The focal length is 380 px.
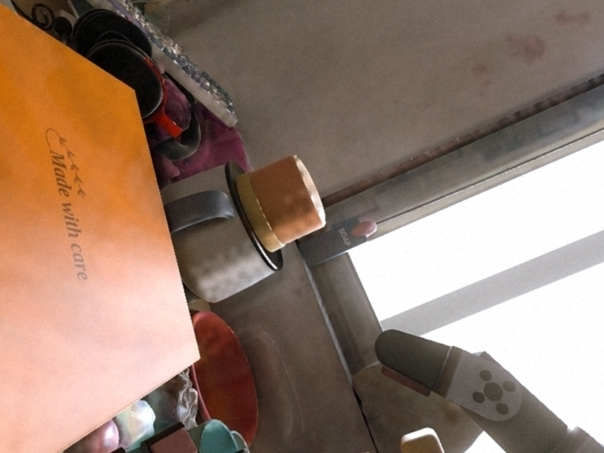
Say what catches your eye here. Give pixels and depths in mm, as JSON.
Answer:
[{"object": "orange cylinder", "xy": [293, 200], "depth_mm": 478}]

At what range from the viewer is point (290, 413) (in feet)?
1.92

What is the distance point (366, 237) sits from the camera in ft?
2.22

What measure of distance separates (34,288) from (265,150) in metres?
0.56

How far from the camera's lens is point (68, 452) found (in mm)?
304

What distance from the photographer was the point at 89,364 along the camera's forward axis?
9.86 inches

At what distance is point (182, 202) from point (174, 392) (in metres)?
0.20

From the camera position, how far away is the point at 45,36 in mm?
302

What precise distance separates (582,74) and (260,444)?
0.82m

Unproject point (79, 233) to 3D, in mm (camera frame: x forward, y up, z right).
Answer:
(276, -5, -162)

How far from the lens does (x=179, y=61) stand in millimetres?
643

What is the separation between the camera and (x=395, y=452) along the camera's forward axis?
0.54 metres

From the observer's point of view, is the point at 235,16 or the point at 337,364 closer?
the point at 337,364

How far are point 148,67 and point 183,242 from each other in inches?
9.17

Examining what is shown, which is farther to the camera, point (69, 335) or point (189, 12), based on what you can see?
point (189, 12)

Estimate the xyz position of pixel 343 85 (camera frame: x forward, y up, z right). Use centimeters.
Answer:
(76.1, 28.3, 8.4)

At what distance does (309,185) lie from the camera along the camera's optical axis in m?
0.49

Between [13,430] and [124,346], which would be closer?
[13,430]
